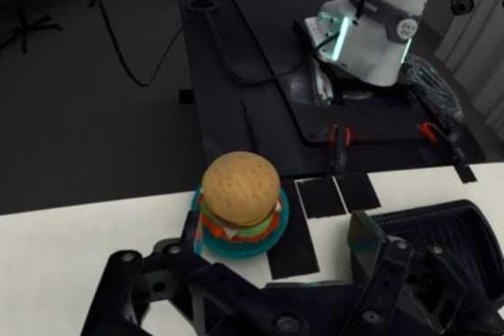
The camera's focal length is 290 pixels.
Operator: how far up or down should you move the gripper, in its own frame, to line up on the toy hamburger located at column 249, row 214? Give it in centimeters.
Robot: down: 2.6
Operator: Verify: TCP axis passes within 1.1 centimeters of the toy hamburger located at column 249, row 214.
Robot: no
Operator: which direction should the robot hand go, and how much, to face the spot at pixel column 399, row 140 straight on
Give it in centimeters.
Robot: right: 26.3 / up: 0.1
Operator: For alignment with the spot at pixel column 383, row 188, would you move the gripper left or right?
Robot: right
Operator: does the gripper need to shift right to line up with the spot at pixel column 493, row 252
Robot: yes
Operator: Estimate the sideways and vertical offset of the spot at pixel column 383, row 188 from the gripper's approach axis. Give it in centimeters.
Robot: right: 16.9 / down: 4.0
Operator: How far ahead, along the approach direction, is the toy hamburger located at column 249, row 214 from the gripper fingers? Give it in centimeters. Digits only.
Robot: 5.2
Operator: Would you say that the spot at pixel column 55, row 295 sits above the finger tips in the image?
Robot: no
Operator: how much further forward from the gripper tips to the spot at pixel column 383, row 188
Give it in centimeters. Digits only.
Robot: 15.4
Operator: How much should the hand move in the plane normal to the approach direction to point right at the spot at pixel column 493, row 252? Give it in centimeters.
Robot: right: 32.6 / down: 8.8
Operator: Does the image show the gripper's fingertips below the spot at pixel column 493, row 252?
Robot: no
